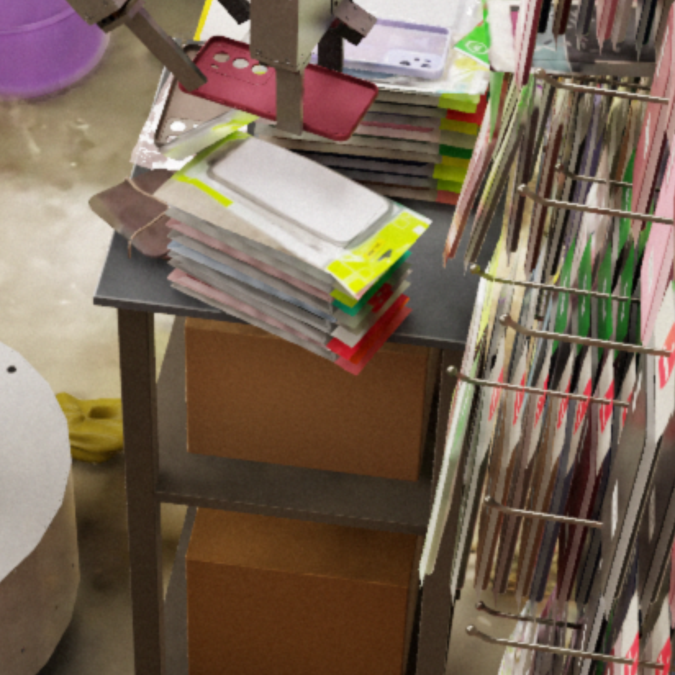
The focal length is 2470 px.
Input: Depth check: which is nearer the camera, the spot at (284, 451) or the spot at (354, 115)?
Options: the spot at (354, 115) | the spot at (284, 451)
Output: the spot at (354, 115)
Input: which one is more distant the packaged phone case at (285, 203) or the spot at (570, 528)
Options: the spot at (570, 528) | the packaged phone case at (285, 203)
Output: the packaged phone case at (285, 203)
Input: Estimate how far the packaged phone case at (285, 203) lies from the spot at (284, 451) in the physical scene.
Options: 0.11 m | 0.44 m | 0.22 m | 0.87 m
Output: 0.44 m
Input: camera to the spot at (161, 647) distance pls
Options: 1.70 m | 2.76 m | 1.05 m | 4.48 m
Output: 2.76 m
Input: Let me know the depth of the spot at (221, 27).
Options: 2.60 m | 1.65 m
Output: 2.60 m
Input: How far into the scene is the spot at (181, 548), counting from the camera?
Options: 2.99 m | 1.65 m
Output: 2.99 m
Input: what depth is the spot at (187, 657) at
Options: 4.16 m | 2.88 m | 1.99 m | 1.38 m
Output: 2.88 m
Input: how far is the spot at (161, 647) from the spot at (354, 115) in real life
Options: 1.62 m | 0.83 m
Output: 0.83 m
